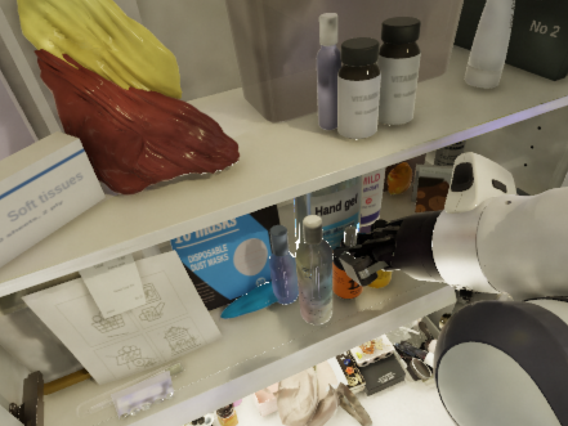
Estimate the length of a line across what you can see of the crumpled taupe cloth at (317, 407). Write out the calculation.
Actual size ≈ 18.3 cm
Edge pixels: (282, 424), (351, 392)
Size in the image = sqrt((351 - 282)^2 + (424 - 392)^2) = 76 px
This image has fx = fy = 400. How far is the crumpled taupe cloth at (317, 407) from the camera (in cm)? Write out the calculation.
Distance from the camera = focal length * actual size / size in the image = 400 * 18.3 / 76 = 96.3 cm
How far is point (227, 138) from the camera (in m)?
0.42
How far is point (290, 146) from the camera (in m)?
0.46
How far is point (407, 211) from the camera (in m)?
0.74
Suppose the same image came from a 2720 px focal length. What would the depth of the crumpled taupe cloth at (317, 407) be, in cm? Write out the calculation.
Distance from the camera = focal length * actual size / size in the image = 2720 * 18.3 / 76 = 654.9 cm
